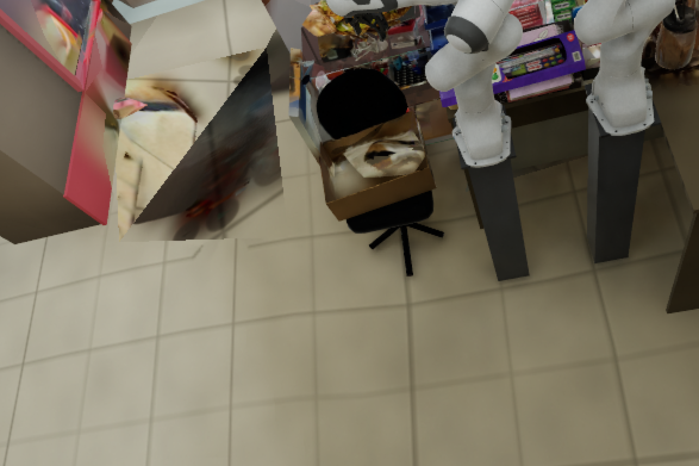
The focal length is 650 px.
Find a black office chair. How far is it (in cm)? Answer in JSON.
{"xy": [347, 110], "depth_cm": 272.1}
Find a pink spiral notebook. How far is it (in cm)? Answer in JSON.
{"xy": [538, 86], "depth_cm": 219.1}
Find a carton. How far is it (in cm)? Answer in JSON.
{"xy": [351, 186], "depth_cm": 288.4}
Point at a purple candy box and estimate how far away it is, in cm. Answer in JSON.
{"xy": [570, 64], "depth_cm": 214.9}
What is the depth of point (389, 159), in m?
2.766
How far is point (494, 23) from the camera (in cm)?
146.1
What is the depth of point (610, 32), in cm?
169.7
